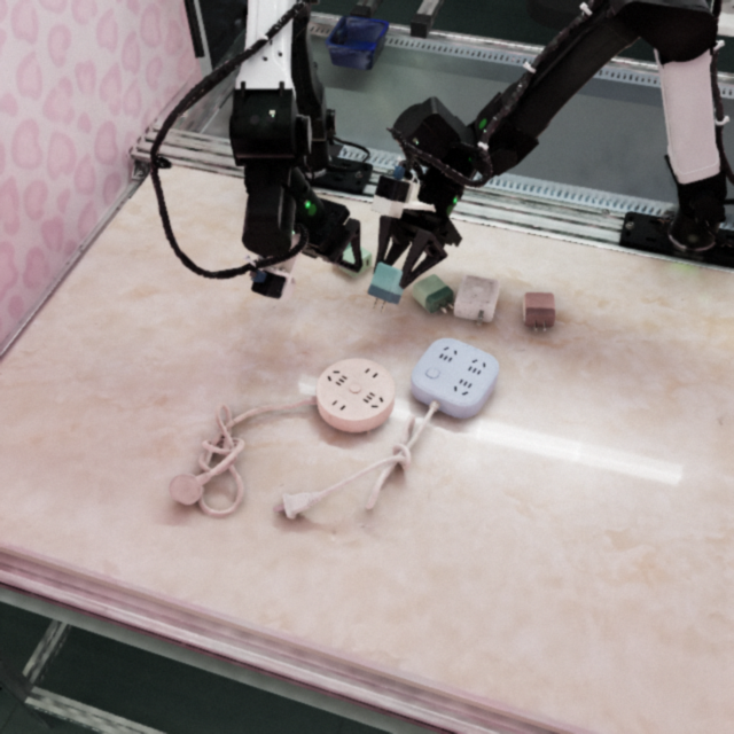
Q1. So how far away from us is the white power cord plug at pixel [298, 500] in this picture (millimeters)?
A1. 993 millimetres.

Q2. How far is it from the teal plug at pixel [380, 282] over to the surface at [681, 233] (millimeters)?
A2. 463 millimetres.

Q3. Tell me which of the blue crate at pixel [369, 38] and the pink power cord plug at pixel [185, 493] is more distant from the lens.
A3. The blue crate.

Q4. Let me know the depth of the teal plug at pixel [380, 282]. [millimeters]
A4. 1135 millimetres.

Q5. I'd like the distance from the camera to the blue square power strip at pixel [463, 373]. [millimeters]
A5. 1101 millimetres.

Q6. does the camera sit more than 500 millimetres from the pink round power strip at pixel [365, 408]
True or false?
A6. True.

